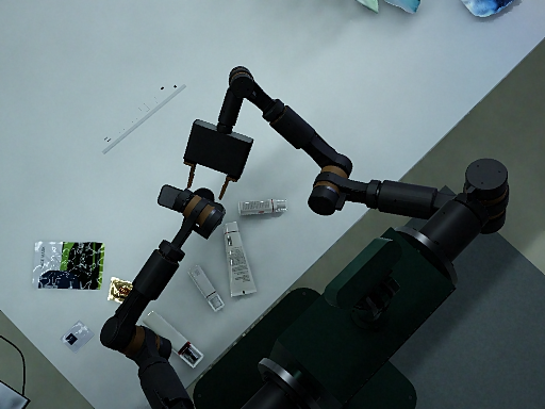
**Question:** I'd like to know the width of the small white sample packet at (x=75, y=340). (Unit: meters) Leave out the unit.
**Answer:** 0.06

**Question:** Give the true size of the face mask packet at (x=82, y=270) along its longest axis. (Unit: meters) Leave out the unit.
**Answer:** 0.16

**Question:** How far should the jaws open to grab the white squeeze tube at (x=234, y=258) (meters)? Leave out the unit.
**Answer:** 0.05

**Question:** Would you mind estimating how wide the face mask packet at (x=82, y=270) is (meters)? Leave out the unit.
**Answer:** 0.12

